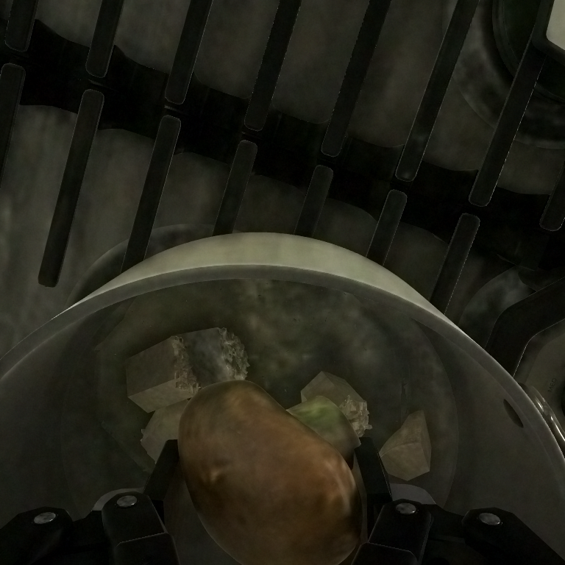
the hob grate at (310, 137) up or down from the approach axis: up
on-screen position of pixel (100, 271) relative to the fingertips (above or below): above
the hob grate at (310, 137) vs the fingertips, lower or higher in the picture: higher
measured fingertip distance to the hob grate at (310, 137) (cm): 15.7
